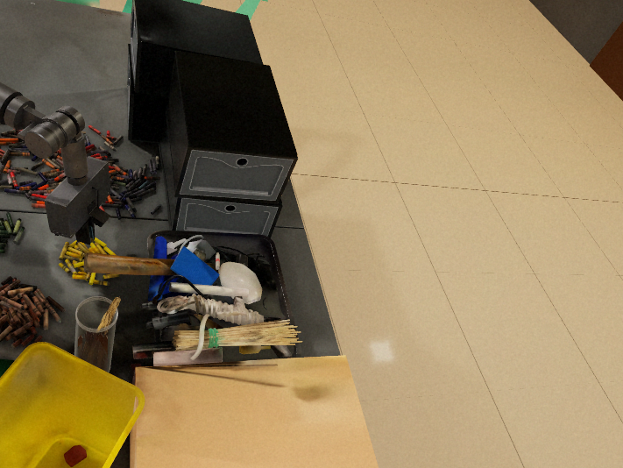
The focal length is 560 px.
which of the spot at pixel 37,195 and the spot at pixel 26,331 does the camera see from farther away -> the spot at pixel 37,195
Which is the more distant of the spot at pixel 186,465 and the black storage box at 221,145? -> the black storage box at 221,145
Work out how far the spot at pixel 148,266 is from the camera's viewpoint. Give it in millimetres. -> approximately 1099 millimetres
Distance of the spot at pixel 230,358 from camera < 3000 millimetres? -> yep
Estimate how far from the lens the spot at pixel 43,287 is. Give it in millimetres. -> approximately 1107 millimetres
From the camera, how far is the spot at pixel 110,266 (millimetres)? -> approximately 1062 millimetres
